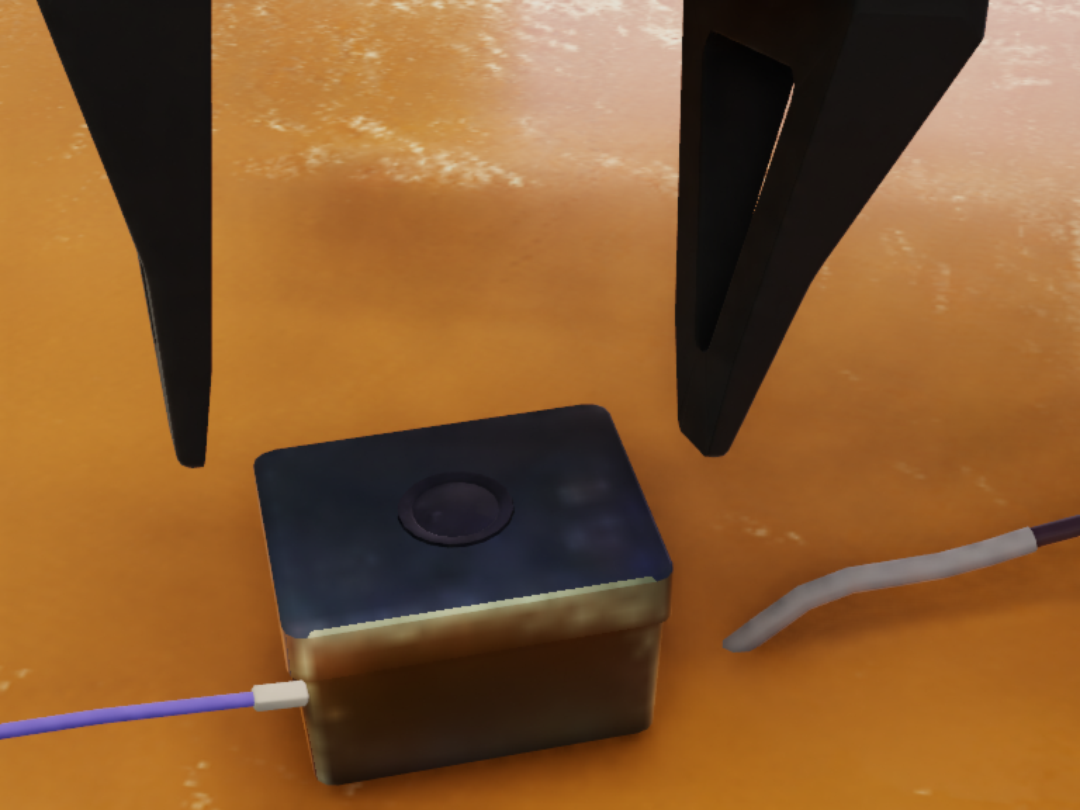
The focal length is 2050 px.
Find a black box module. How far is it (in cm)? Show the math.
Location: (397, 560)
Edge pixels: (278, 622), (669, 554)
Span in the image = √((669 − 278)² + (622 − 554)²) = 397 px
Real span ≈ 5.3 cm
Distance = focal length × real span / span in the image = 2050 × 5.3 / 397 = 27.4 cm
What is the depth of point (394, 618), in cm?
26.6
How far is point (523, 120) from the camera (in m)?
0.439
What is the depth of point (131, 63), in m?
0.239
